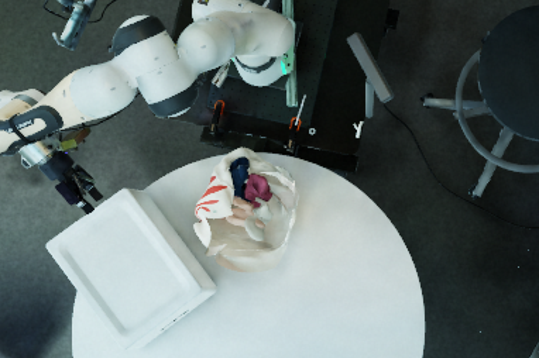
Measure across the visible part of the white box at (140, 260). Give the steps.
Physical span ≈ 30.2 cm
Endpoints: (86, 301), (177, 234)
Span in the image = √((177 - 86)² + (301 - 234)²) = 113 px
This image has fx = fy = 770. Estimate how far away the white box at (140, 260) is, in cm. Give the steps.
Distance from the camera = focal length · physical span / span in the image = 770 · 30.2 / 113 = 205.8 cm
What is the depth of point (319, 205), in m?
2.272
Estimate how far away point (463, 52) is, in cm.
310.2
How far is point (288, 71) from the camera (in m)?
2.219
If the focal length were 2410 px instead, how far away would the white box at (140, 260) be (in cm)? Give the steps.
Distance from the camera = focal length · physical span / span in the image = 2410 · 30.2 / 113 = 644.1 cm
